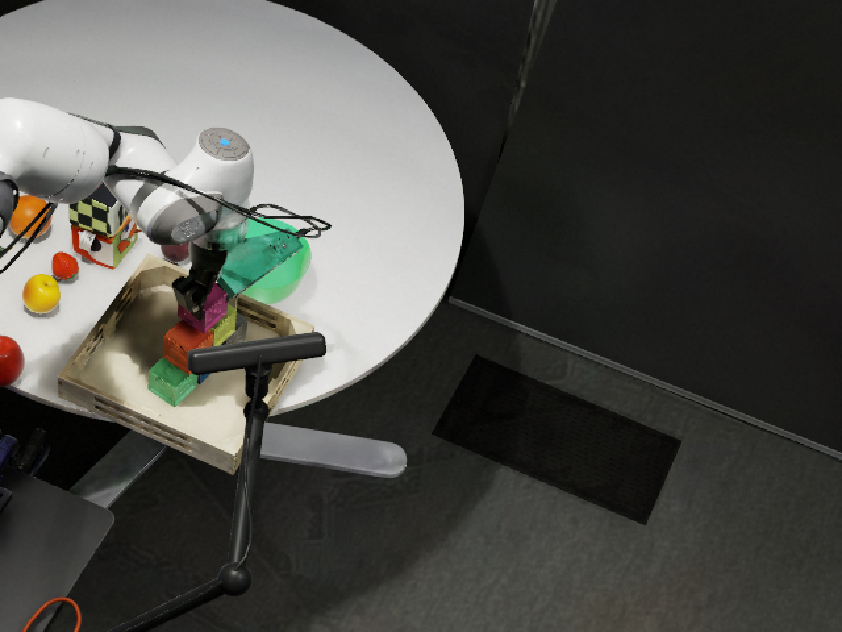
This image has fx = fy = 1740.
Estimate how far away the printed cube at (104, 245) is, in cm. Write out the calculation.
Physical size ≈ 9.7 cm
Endpoints: (73, 248), (134, 244)
Apparent size = √((134 − 73)² + (248 − 244)²) = 61 px
Distance from the camera = focal length × physical size / apparent size = 1740 × 9.7 / 61 = 276.7 cm
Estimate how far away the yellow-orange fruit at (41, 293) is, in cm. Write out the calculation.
Physical size ≈ 6.2 cm
Endpoints: (41, 273), (41, 313)
Apparent size = 313 − 273 = 40 px
Distance from the camera = focal length × physical size / apparent size = 1740 × 6.2 / 40 = 269.7 cm
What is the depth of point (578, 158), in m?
3.40
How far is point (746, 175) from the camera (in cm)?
327.3
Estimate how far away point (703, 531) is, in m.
3.59
